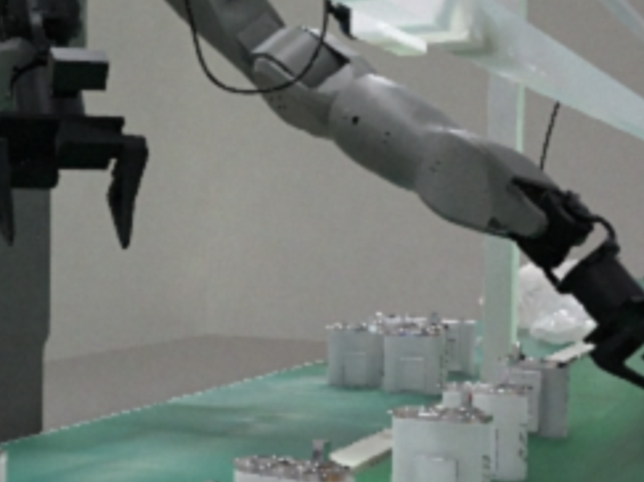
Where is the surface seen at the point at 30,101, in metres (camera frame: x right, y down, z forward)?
(-0.234, -0.112, 1.020)

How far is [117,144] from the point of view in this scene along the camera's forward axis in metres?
1.012

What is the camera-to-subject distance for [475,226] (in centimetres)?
137.6

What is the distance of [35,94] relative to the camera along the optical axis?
3.352 ft

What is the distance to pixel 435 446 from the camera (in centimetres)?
96.7

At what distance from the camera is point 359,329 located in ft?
5.559

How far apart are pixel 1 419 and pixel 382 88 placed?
1.941ft

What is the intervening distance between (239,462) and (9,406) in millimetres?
813

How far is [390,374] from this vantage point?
1650 mm

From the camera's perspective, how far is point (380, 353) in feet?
5.575

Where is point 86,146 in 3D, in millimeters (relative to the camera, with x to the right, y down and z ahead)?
(-186, -74, 1005)

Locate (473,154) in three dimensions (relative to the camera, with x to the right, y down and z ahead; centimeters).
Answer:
(15.8, -9.1, 138.9)

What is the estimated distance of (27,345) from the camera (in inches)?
59.80

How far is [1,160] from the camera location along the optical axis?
0.964m

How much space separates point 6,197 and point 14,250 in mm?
555
